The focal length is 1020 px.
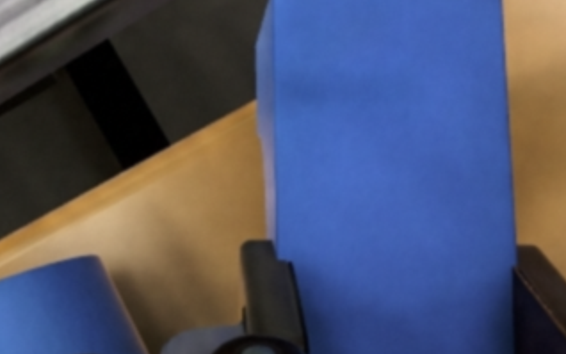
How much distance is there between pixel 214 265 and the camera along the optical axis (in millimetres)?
215

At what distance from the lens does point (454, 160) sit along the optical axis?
159 millimetres

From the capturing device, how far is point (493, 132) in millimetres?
160

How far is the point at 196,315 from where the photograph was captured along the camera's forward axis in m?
0.21

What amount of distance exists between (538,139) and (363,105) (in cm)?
7.6

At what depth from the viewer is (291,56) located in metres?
0.16

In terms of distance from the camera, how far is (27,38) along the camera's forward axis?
0.30m

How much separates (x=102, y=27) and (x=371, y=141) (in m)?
0.19

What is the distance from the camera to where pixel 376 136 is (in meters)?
0.16

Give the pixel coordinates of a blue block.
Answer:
[362, 109]

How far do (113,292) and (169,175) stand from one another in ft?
0.11

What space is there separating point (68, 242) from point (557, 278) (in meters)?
0.10

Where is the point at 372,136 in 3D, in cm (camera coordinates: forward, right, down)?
(15.8, 1.4, -0.6)

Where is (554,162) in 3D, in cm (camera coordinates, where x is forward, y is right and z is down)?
(22.2, 5.7, -0.3)

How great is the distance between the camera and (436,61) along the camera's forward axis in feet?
0.53
